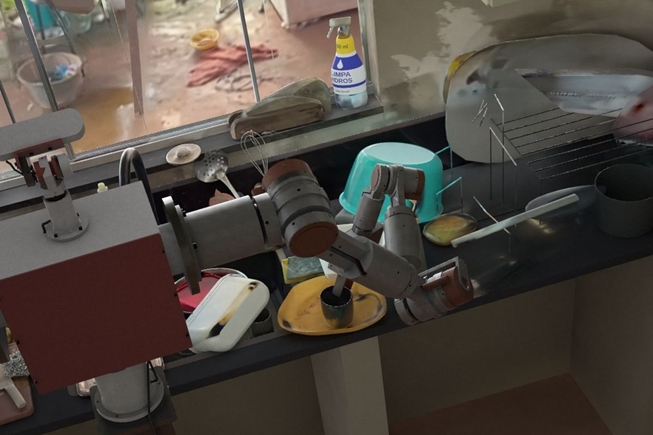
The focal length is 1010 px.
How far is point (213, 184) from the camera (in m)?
2.670
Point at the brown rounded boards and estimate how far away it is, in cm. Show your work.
Position in the image: (284, 111)
Opposite edges: (230, 126), (321, 103)
Size in pixels = √((321 - 230)² + (126 - 103)²) = 94 px
True size ≈ 24.5 cm
Depth = focal length · true size / size in pixels = 1010 · 24.5 / 94 = 263.2 cm
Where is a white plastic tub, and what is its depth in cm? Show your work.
Position in the image: (206, 331)
Opposite edges: (194, 352), (253, 279)
Size in pixels = √((253 - 194)² + (352 - 279)²) = 94 px
True size ≈ 23.3 cm
Depth = focal length · true size / size in pixels = 1010 · 23.3 / 94 = 250.4 cm
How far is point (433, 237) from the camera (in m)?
2.577
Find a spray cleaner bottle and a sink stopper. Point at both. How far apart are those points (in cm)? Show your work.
Spray cleaner bottle: pixel (350, 63), depth ≈ 256.8 cm
Sink stopper: pixel (190, 155), depth ≈ 260.8 cm
Gap in the image plane ≈ 46.8 cm
Depth gap = 260.8 - 256.8 = 4.0 cm
Total distance = √(gap in the image plane² + depth gap²) = √(46.8² + 4.0²) = 47.0 cm
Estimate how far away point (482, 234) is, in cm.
243.1
